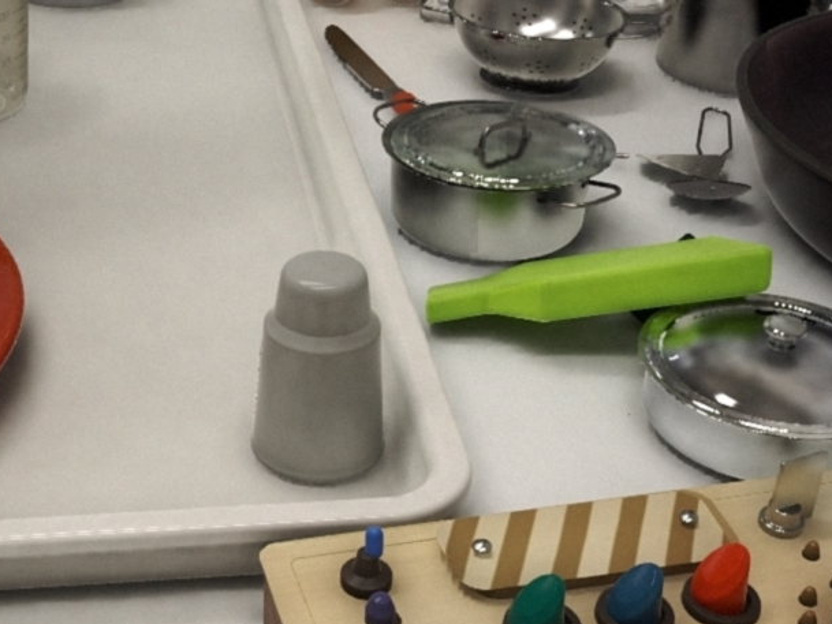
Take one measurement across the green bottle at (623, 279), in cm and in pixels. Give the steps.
Actual size: about 13.2 cm
Opposite edges: (426, 305), (771, 260)
Size in pixels = sqrt((771 - 426)^2 + (305 - 260)^2) = 348 px
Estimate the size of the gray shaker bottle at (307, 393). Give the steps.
Actual size: about 4.2 cm
Opposite edges: (257, 391), (382, 396)
Size in pixels = sqrt((382 - 257)^2 + (396 - 391)^2) = 125 px
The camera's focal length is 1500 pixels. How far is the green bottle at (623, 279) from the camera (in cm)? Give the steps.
Distance from the camera = focal length * actual size / size in pixels = 1500 * 13.2 / 348 = 56.9 cm
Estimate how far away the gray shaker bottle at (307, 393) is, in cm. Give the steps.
Distance from the camera = focal length * actual size / size in pixels = 1500 * 4.2 / 125 = 50.4 cm
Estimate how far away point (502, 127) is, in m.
0.655
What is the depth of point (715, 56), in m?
0.821
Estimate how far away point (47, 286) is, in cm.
61.2
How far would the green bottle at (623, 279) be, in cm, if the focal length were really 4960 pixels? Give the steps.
Distance from the camera = focal length * actual size / size in pixels = 4960 * 13.2 / 348 = 188.1 cm
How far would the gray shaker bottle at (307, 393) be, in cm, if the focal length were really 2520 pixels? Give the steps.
Distance from the camera = focal length * actual size / size in pixels = 2520 * 4.2 / 125 = 84.7 cm
